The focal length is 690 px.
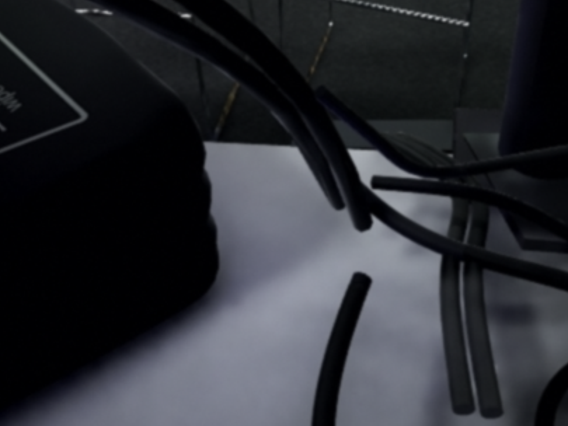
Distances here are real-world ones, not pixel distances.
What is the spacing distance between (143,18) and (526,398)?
159mm

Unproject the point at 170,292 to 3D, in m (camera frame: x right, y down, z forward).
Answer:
(-0.038, 0.027, 0.233)

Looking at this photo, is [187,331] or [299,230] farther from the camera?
[299,230]

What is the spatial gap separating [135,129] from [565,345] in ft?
0.49

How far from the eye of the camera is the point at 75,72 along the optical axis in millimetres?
223

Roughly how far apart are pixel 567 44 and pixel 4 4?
0.669ft

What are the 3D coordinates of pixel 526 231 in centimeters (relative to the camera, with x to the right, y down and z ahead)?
(8.6, 0.7, 24.7)

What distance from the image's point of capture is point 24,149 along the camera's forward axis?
0.20 m

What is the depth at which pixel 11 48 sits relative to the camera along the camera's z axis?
23.8 centimetres

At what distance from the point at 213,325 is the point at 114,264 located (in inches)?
1.79

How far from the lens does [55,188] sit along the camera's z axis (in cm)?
18.5

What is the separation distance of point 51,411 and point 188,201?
80 millimetres

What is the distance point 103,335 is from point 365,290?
9.1 centimetres

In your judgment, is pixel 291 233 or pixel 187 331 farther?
pixel 291 233

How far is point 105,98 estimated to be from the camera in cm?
21.0

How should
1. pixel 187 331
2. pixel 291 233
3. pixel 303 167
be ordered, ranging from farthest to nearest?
1. pixel 303 167
2. pixel 291 233
3. pixel 187 331

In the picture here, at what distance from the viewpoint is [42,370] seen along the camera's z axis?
8.67 inches

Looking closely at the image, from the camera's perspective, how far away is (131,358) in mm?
231

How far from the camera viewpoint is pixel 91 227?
0.20 meters

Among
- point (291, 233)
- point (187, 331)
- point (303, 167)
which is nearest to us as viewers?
point (187, 331)

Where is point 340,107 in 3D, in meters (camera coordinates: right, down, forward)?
(0.014, -0.027, 0.175)

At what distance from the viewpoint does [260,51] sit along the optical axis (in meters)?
0.16
